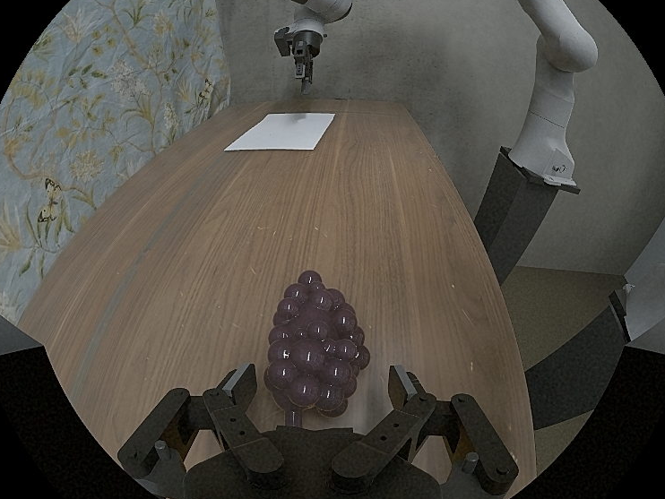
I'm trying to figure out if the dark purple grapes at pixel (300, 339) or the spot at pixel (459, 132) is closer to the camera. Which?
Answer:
the dark purple grapes at pixel (300, 339)
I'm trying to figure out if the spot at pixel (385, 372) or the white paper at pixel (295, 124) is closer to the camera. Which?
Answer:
the spot at pixel (385, 372)
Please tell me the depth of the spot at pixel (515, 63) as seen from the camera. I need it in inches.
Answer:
24.8 inches
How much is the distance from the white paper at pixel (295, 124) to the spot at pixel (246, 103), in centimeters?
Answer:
52.2 centimeters
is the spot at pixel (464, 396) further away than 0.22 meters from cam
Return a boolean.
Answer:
false
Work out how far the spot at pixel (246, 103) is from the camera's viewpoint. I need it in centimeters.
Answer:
94.1 centimeters
